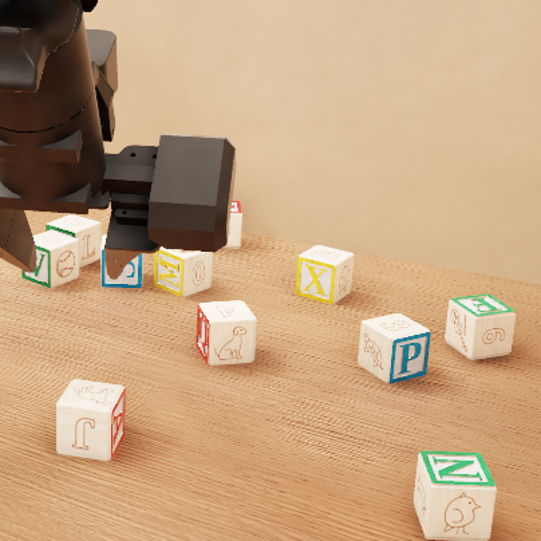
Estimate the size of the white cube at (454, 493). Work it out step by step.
Real size ~ 4.1 cm
Opposite edges: (453, 540), (456, 451)
Size in pixels = sqrt((456 - 453)**2 + (540 - 451)**2) = 89 px
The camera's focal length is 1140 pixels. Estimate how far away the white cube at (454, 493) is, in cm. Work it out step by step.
Distance = focal length * real size / size in pixels = 1140 * 4.1 / 89 = 52.5 cm
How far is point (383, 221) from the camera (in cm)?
87.1
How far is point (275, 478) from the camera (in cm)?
57.6
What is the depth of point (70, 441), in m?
0.588
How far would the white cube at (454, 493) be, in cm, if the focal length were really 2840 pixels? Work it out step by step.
Distance = focal length * real size / size in pixels = 2840 * 4.1 / 89 = 130.8 cm
